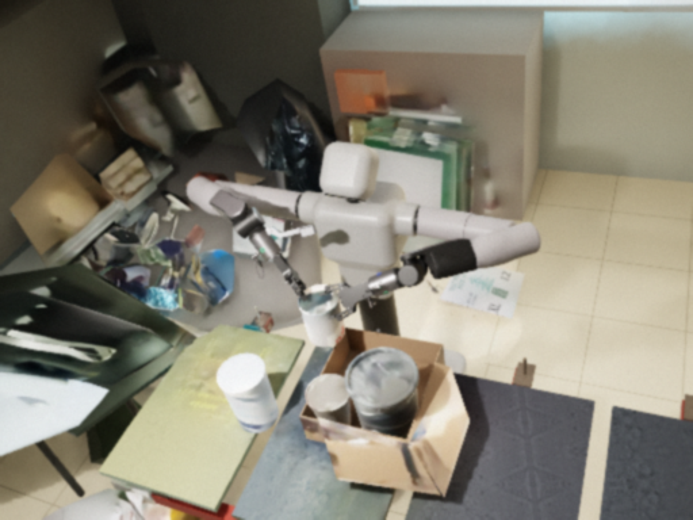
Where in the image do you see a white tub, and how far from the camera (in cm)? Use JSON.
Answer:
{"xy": [241, 389], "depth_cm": 182.7}

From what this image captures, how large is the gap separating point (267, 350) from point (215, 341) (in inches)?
7.49

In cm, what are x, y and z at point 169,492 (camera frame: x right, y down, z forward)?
(-48.3, 63.5, 186.1)

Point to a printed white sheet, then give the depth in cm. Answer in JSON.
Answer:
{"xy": [494, 280], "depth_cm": 346.0}

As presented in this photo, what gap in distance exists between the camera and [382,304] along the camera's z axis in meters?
2.293

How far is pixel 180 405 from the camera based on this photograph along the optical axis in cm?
207.9

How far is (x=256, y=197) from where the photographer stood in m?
2.134

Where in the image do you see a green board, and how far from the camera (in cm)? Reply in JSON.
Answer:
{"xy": [182, 451], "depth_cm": 195.3}

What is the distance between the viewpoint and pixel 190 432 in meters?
1.998

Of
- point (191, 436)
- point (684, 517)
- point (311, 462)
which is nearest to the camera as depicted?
point (684, 517)

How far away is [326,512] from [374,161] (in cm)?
94.3

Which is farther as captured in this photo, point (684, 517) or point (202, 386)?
point (202, 386)

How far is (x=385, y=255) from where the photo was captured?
6.751 ft

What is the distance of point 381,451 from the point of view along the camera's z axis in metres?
1.729

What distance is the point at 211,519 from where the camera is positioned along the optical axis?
1.874 meters

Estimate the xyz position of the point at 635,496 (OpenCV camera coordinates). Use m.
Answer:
(0.702, 0.574, 1.651)

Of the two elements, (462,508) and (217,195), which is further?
(217,195)

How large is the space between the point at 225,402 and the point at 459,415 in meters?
0.715

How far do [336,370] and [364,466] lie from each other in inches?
14.71

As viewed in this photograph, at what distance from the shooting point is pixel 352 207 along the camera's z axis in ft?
6.605
